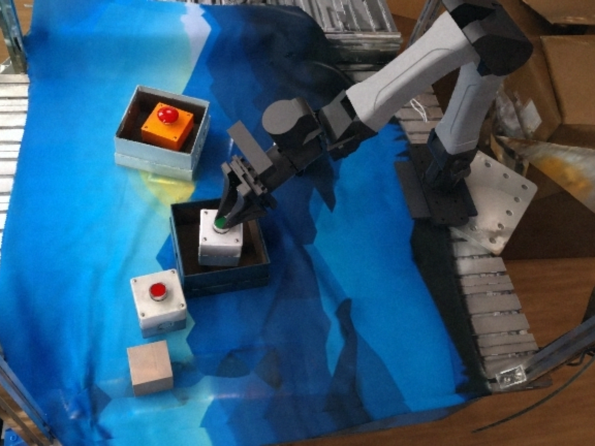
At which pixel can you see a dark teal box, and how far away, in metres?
(201, 290), 0.962 metres

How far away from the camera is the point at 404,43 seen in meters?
2.62

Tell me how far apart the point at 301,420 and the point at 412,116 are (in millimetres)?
739

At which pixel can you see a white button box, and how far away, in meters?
(219, 249), 0.948 meters

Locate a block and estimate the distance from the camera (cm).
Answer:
(145,379), 83.4 cm

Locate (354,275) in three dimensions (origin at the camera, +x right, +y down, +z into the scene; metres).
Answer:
(0.105, 0.096, 1.058)

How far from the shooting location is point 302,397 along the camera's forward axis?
0.92m

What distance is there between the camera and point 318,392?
0.93 meters

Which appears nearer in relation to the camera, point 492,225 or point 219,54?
point 492,225

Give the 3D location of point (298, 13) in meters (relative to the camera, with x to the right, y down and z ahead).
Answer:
(0.001, -0.478, 1.310)

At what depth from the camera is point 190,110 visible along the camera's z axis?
3.798 ft

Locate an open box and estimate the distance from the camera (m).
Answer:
(143,109), 1.175 m

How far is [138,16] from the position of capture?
1.23 meters

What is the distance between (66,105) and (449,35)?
77.9 cm

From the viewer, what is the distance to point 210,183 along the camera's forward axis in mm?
1117

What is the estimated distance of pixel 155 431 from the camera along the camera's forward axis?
0.85 metres

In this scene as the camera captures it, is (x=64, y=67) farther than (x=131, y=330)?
Yes

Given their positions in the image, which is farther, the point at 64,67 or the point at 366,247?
the point at 64,67

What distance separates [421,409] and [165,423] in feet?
1.35

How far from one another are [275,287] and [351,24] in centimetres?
69.7

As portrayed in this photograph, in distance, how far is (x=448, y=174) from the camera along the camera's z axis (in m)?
1.09
